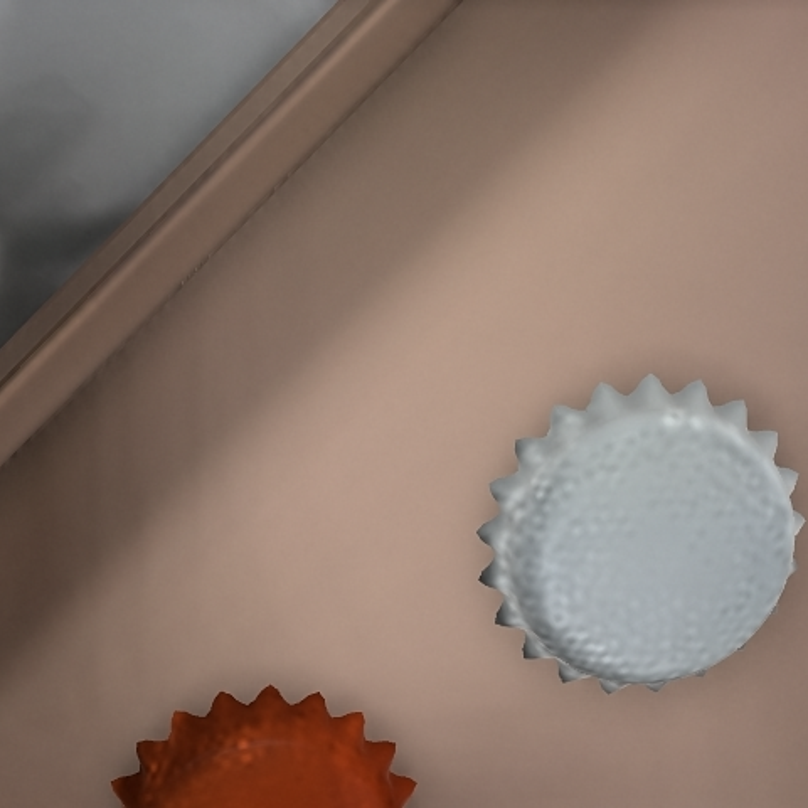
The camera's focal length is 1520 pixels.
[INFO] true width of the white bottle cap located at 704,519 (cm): 3
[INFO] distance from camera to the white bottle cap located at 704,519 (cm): 14
